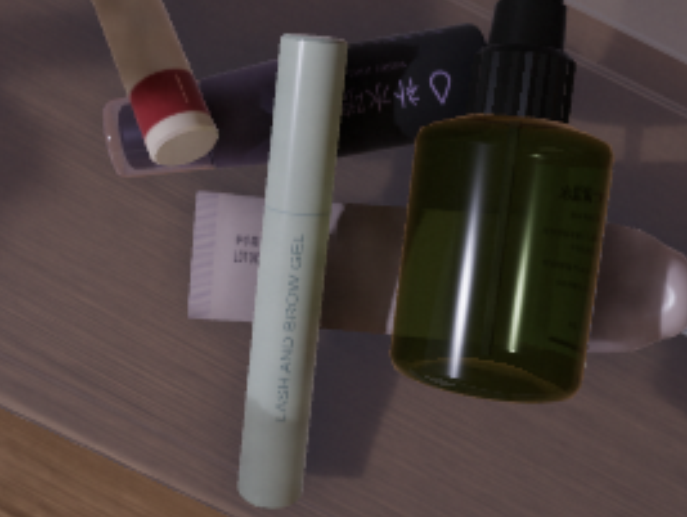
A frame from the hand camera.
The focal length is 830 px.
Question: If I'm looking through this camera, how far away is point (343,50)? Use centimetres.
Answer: 17.5 centimetres

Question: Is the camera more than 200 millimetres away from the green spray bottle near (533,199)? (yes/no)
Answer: no

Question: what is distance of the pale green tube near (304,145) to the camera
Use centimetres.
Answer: 17.7 centimetres

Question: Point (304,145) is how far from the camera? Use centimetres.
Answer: 17.7 centimetres

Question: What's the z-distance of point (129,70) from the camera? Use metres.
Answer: 0.178 metres

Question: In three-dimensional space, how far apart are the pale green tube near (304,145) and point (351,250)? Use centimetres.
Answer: 4.2 centimetres

